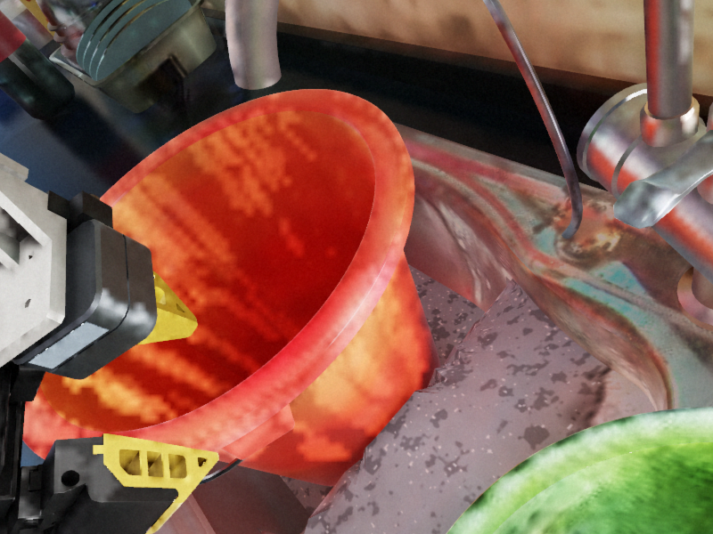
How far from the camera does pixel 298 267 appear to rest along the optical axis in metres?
0.63

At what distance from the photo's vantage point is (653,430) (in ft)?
0.68

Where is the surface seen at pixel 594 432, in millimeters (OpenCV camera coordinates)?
(102, 71, 218)

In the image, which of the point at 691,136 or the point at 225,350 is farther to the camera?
the point at 225,350

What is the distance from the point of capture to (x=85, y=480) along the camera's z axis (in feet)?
0.64

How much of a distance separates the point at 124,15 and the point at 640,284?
0.82 m

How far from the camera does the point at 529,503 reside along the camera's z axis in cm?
21.8

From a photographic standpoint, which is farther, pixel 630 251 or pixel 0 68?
pixel 0 68

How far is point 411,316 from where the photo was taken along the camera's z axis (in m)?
0.44

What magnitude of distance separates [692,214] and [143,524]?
29.8 cm

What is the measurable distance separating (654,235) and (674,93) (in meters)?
0.14

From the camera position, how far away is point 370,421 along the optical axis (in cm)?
43.3

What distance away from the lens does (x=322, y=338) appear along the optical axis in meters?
0.30

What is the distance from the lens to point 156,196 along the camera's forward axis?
0.54m

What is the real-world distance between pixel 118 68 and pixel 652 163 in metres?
0.82

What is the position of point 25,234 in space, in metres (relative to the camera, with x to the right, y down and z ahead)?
(-0.112, -0.011, 0.186)

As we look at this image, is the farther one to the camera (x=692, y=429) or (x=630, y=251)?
(x=630, y=251)
